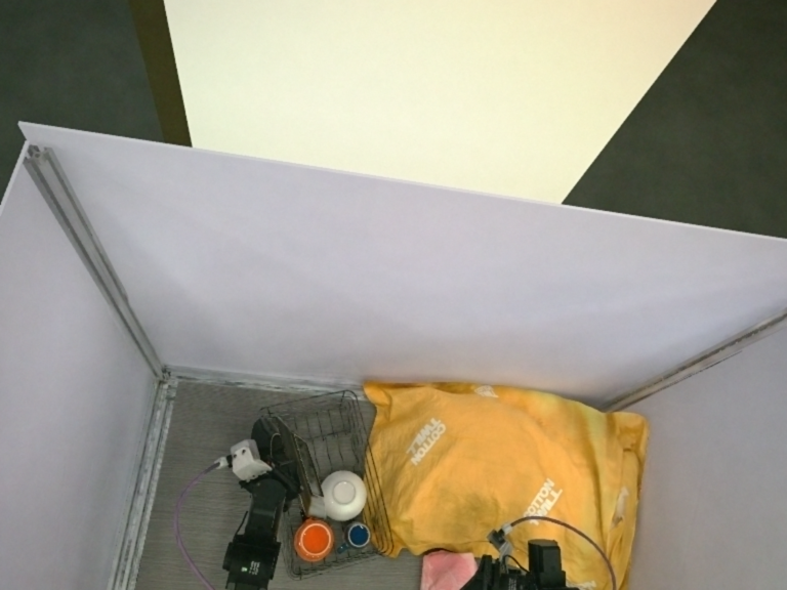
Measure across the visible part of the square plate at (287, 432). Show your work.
True size ≈ 21.4 cm
Opposite edges: (287, 423), (319, 519)
Size in the image = √((319 − 287)² + (519 − 423)²) = 101 px
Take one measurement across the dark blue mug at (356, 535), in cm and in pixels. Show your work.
True size ≈ 7.4 cm
Opposite edges: (351, 550), (362, 522)
Size in the image = √((362 − 351)² + (550 − 522)²) = 30 px
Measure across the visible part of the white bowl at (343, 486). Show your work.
True size ≈ 11.4 cm
Opposite edges: (340, 471), (348, 519)
Size in the image = √((348 − 340)² + (519 − 471)²) = 49 px
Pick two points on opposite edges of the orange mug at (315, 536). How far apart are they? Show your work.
True size ≈ 8.8 cm
Opposite edges: (296, 532), (333, 540)
Size in the image = √((333 − 296)² + (540 − 532)²) = 38 px
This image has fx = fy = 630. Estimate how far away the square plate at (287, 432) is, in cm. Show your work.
Depth = focal length × true size / size in the image = 630 × 21.4 / 101 = 133.5 cm
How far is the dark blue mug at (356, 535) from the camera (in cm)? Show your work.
Depth = focal length × true size / size in the image = 630 × 7.4 / 30 = 155.4 cm
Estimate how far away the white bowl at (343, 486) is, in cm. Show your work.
Depth = focal length × true size / size in the image = 630 × 11.4 / 49 = 146.6 cm
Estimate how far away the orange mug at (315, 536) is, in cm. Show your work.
Depth = focal length × true size / size in the image = 630 × 8.8 / 38 = 145.9 cm
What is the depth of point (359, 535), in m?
1.462
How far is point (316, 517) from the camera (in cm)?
131.3
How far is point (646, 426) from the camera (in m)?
1.526
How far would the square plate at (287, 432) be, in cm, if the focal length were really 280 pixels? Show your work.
Depth = focal length × true size / size in the image = 280 × 21.4 / 101 = 59.3 cm
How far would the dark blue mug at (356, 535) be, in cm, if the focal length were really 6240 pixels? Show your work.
Depth = focal length × true size / size in the image = 6240 × 7.4 / 30 = 1539.2 cm
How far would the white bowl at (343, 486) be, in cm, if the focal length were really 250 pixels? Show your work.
Depth = focal length × true size / size in the image = 250 × 11.4 / 49 = 58.2 cm
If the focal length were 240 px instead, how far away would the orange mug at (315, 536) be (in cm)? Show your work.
Depth = focal length × true size / size in the image = 240 × 8.8 / 38 = 55.6 cm
